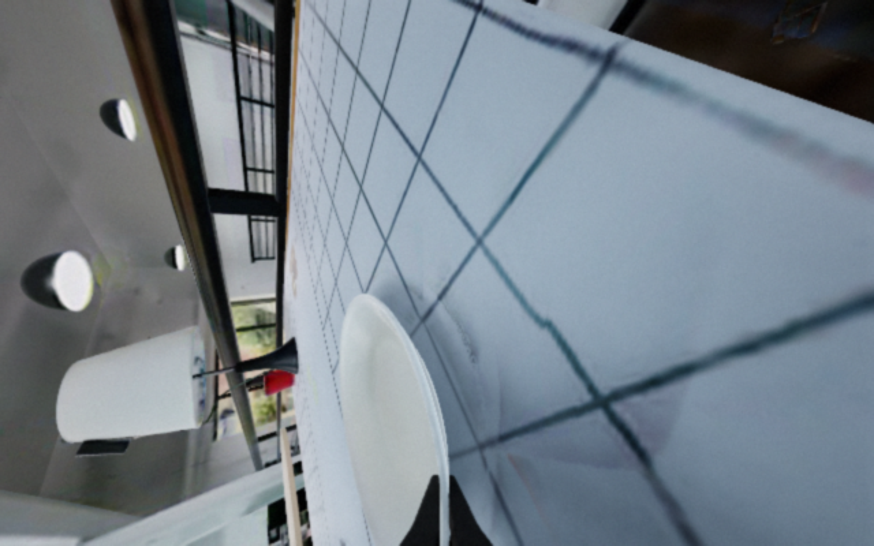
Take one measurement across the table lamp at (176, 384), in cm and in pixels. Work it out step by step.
True size ≈ 19.9 cm
Opposite edges: (161, 335), (190, 428)
Size in pixels = √((190 - 161)² + (428 - 335)²) = 97 px
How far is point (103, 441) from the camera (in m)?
0.473
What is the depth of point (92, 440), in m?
0.467
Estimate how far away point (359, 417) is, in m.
0.210
